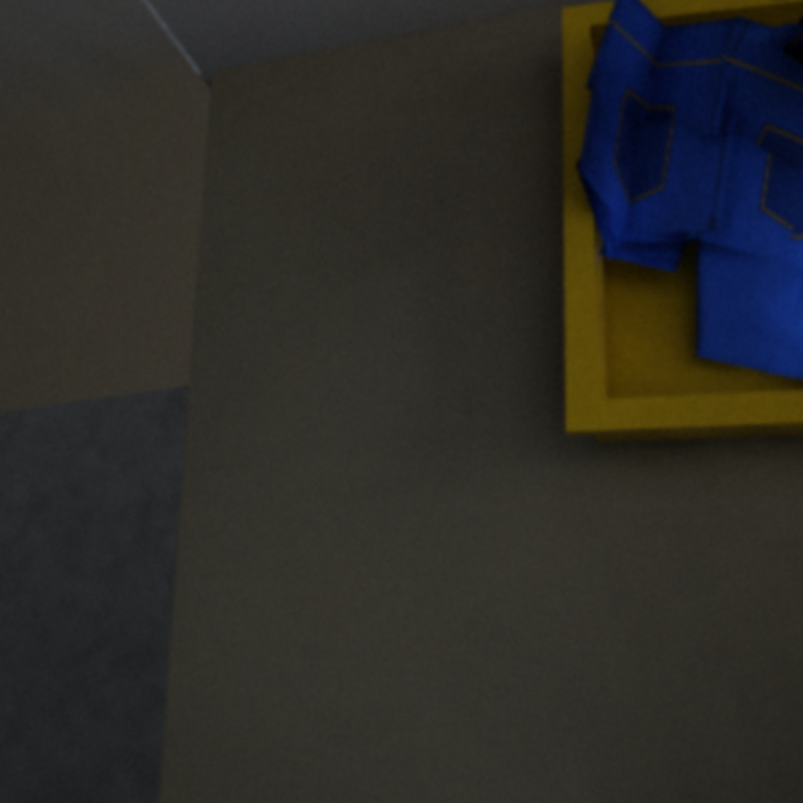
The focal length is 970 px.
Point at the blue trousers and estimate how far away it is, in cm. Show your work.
Pixel: (777, 255)
Endpoints: (709, 358), (780, 26)
Apparent size = √((780 - 709)² + (358 - 26)²) = 340 px
Actual size ≈ 23.6 cm
Depth = focal length · actual size / apparent size = 970 · 23.6 / 340 = 67.3 cm
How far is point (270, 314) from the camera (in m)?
0.815
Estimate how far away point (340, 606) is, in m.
0.700
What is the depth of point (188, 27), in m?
0.891
